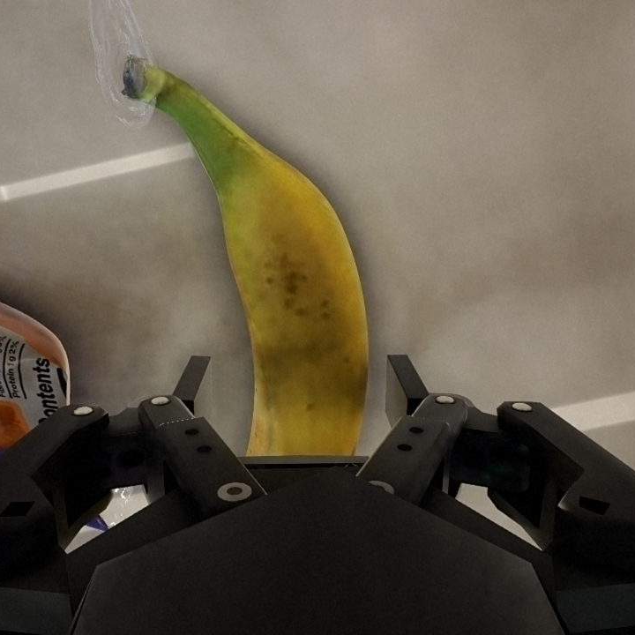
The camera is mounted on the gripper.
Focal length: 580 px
Question: In its own camera frame, must the tool tip rise or drop to point straight at point (x=368, y=429)?
Answer: down

Question: Please report the left/right offset of point (x=368, y=429) from the gripper.
Answer: right 0.027 metres

Question: i need the depth for point (x=368, y=429)
Answer: approx. 0.225 metres

